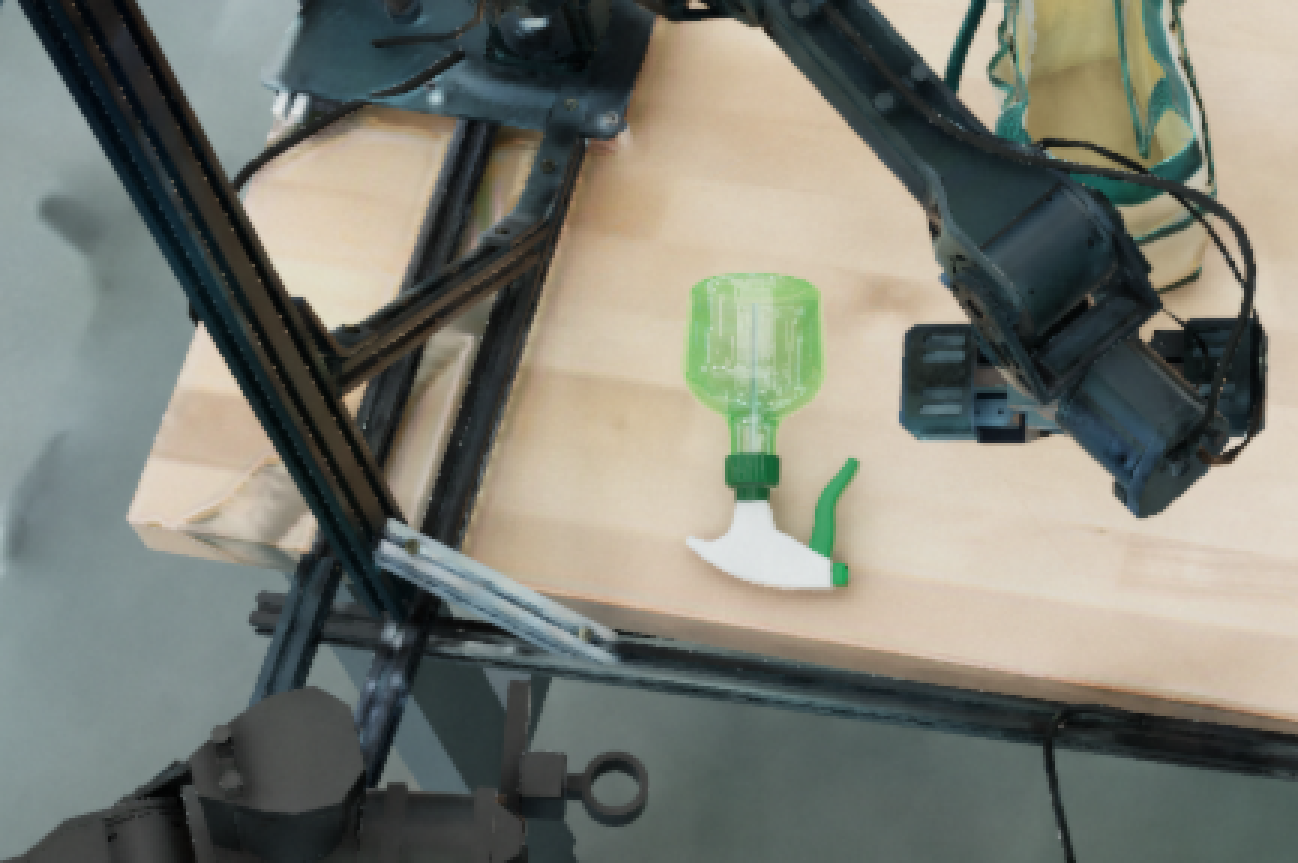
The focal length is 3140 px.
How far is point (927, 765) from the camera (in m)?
2.585
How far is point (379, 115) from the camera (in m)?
1.908
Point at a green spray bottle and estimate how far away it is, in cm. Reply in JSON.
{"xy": [750, 355], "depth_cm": 171.7}
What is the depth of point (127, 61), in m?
1.281
